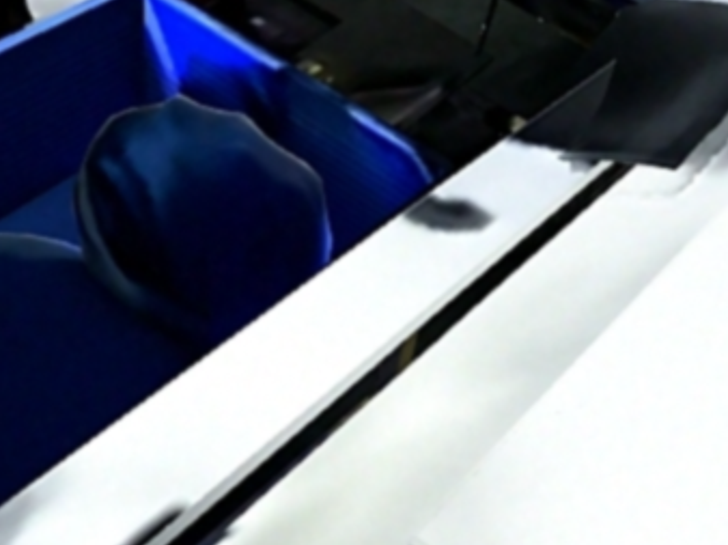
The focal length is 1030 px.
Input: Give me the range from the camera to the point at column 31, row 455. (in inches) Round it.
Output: Approximately 32 inches
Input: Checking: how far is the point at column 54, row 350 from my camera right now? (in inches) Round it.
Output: Approximately 34 inches
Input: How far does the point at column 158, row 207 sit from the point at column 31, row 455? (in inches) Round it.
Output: Approximately 8 inches
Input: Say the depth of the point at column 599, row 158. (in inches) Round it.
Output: Approximately 33 inches
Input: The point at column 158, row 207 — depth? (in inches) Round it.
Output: Approximately 34 inches
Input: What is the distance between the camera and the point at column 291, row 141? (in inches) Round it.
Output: Approximately 41 inches
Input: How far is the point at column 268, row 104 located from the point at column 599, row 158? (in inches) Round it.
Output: Approximately 14 inches
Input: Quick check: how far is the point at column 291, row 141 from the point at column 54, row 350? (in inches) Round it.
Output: Approximately 12 inches
